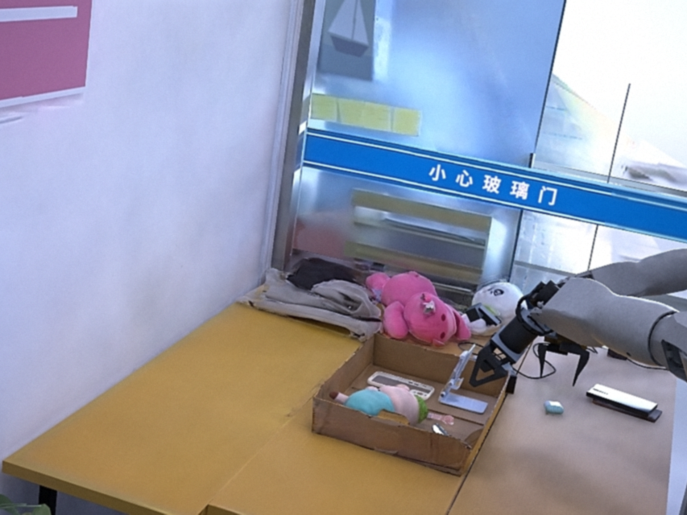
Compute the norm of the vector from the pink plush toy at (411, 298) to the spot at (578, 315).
106 centimeters
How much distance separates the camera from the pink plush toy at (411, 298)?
299 centimeters
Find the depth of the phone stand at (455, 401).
259 centimeters
